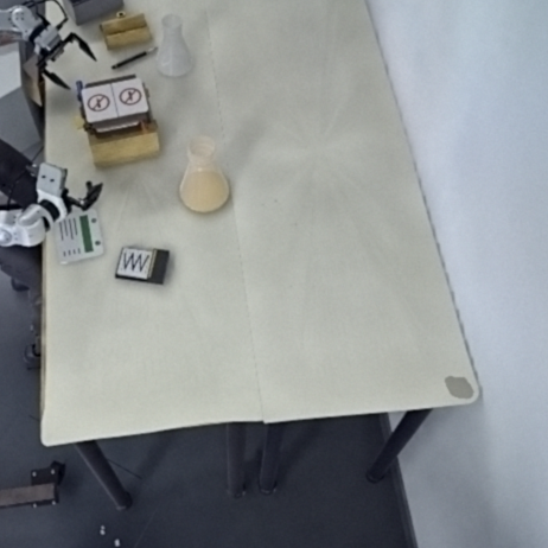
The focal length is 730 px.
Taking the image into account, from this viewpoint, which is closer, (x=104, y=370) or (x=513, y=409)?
(x=513, y=409)

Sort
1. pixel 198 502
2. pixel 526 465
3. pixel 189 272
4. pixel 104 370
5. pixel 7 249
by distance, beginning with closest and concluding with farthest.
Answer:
pixel 526 465
pixel 104 370
pixel 189 272
pixel 7 249
pixel 198 502

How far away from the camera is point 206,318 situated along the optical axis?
4.650ft

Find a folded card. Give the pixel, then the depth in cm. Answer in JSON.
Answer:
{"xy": [128, 95], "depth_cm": 151.9}

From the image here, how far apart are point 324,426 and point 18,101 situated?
1.433m

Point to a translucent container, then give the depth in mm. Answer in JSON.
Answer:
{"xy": [201, 173], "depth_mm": 1450}

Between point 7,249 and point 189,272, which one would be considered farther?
point 7,249

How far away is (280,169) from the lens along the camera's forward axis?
5.233 ft

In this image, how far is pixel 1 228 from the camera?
4.331ft

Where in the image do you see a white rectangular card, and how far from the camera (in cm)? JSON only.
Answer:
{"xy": [81, 243], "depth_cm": 147.9}

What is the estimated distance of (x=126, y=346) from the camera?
138.0cm

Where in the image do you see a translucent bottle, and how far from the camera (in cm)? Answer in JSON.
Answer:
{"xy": [172, 43], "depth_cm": 164.2}

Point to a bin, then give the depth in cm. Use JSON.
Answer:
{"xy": [82, 6], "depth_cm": 173.6}

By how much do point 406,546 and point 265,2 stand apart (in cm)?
145.5

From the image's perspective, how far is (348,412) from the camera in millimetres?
1343

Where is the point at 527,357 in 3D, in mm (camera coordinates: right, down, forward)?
(390, 130, 1179)

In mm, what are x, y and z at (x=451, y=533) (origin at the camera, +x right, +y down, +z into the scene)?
(383, 565, 1643)

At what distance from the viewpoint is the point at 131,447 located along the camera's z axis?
2.070 m

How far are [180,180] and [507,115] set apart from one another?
0.691m

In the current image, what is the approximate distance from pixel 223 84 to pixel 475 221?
0.694 meters

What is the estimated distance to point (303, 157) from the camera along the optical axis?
1613 millimetres

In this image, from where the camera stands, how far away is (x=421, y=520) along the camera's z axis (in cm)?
186.6
